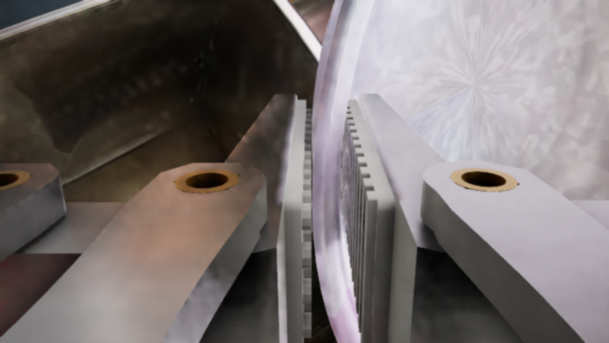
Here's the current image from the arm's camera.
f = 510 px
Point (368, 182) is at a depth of 62 mm.
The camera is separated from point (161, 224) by 39 mm.
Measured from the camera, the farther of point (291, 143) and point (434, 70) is point (434, 70).
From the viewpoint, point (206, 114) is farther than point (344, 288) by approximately 553 mm.
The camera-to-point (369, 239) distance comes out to 59 mm.
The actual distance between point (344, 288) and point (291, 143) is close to 34 mm.
